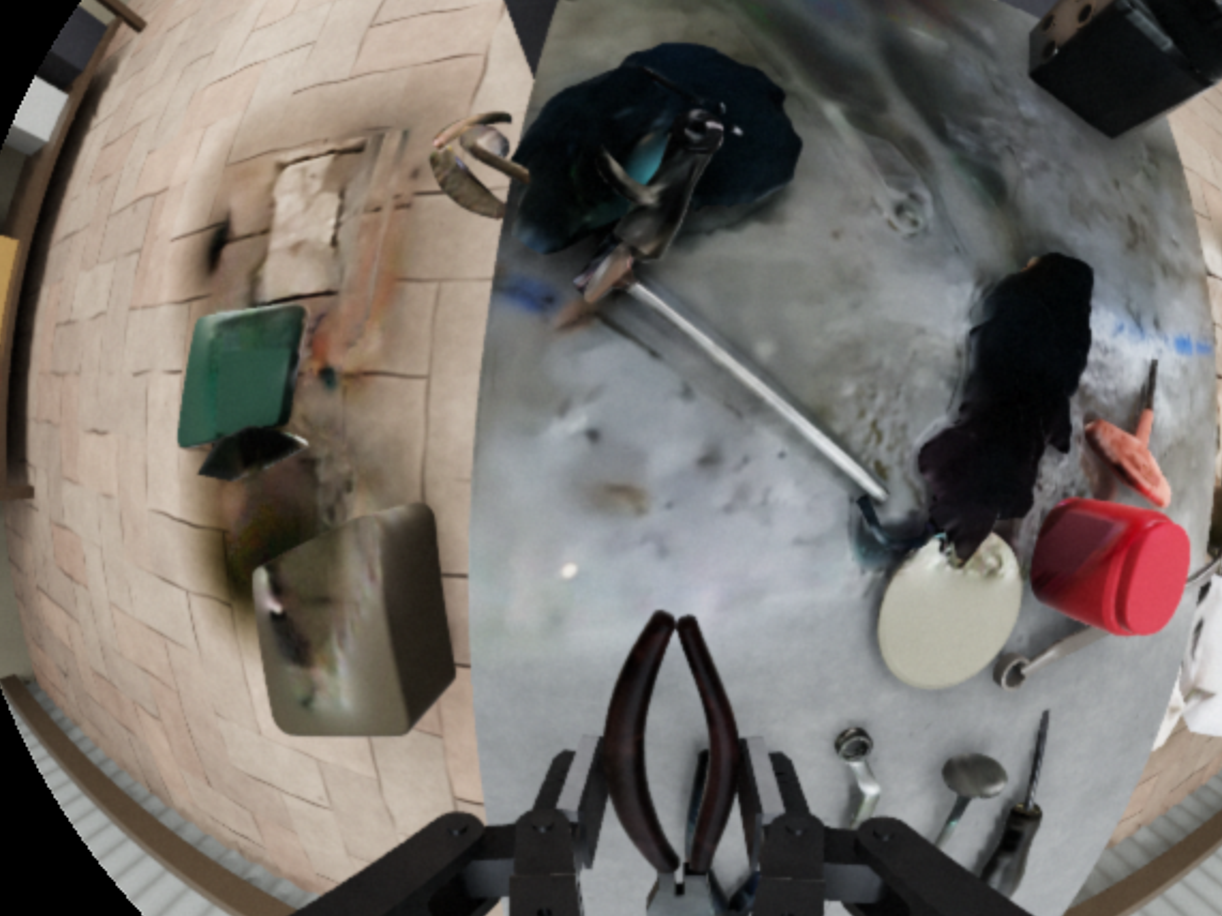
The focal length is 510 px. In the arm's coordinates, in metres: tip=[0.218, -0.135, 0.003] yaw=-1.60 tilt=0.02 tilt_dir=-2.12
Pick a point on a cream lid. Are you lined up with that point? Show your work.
Cream lid: pixel (938, 617)
Going straight down, the gripper lands at: (671, 646)
Offset right in the image ~ 0.127 m
Offset up in the image ~ 0.009 m
Image right, in the arm's axes = (cos(yaw), sin(yaw)) = (cos(-1.60), sin(-1.60)) = (-0.029, -1.000)
Image up, in the arm's axes = (-sin(yaw), cos(yaw)) = (1.000, -0.029)
Move = offset right * image right + offset up * image up = 0.127 * (-0.029, -1.000) + 0.009 * (1.000, -0.029) = (0.005, -0.127) m
Goal = tip + move = (0.218, -0.135) + (0.005, -0.127) = (0.223, -0.262) m
Length of the move = sqrt(0.005**2 + (-0.127)**2) = 0.127 m
Lined up (within 0.02 m)? 0.127 >= 0.02, so no
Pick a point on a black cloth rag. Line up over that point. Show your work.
Black cloth rag: pixel (1036, 390)
Going straight down, the gripper lands at: (671, 646)
Offset right in the image ~ 0.178 m
Offset up in the image ~ 0.117 m
Image right, in the arm's axes = (cos(yaw), sin(yaw)) = (cos(-1.60), sin(-1.60)) = (-0.029, -1.000)
Image up, in the arm's axes = (-sin(yaw), cos(yaw)) = (1.000, -0.029)
Move = offset right * image right + offset up * image up = 0.178 * (-0.029, -1.000) + 0.117 * (1.000, -0.029) = (0.112, -0.181) m
Goal = tip + move = (0.218, -0.135) + (0.112, -0.181) = (0.330, -0.316) m
Length of the move = sqrt(0.112**2 + (-0.181)**2) = 0.213 m
Lined up before the move (within 0.02 m)? 0.213 >= 0.02, so no
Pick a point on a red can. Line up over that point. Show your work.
Red can: pixel (1090, 557)
Going straight down, the gripper lands at: (671, 646)
Offset right in the image ~ 0.192 m
Offset up in the image ~ 0.038 m
Image right, in the arm's axes = (cos(yaw), sin(yaw)) = (cos(-1.60), sin(-1.60)) = (-0.029, -1.000)
Image up, in the arm's axes = (-sin(yaw), cos(yaw)) = (1.000, -0.029)
Move = offset right * image right + offset up * image up = 0.192 * (-0.029, -1.000) + 0.038 * (1.000, -0.029) = (0.032, -0.193) m
Goal = tip + move = (0.218, -0.135) + (0.032, -0.193) = (0.250, -0.328) m
Length of the move = sqrt(0.032**2 + (-0.193)**2) = 0.196 m
Lined up before the move (within 0.02 m)? 0.196 >= 0.02, so no
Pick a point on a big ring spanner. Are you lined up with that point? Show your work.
Big ring spanner: pixel (1049, 655)
Going straight down, the gripper lands at: (671, 646)
Offset right in the image ~ 0.201 m
Offset up in the image ~ -0.024 m
Image right, in the arm's axes = (cos(yaw), sin(yaw)) = (cos(-1.60), sin(-1.60)) = (-0.029, -1.000)
Image up, in the arm's axes = (-sin(yaw), cos(yaw)) = (1.000, -0.029)
Move = offset right * image right + offset up * image up = 0.201 * (-0.029, -1.000) + (-0.024) * (1.000, -0.029) = (-0.030, -0.200) m
Goal = tip + move = (0.218, -0.135) + (-0.030, -0.200) = (0.188, -0.335) m
Length of the move = sqrt((-0.030)**2 + (-0.200)**2) = 0.202 m
Lined up (within 0.02 m)? 0.202 >= 0.02, so no
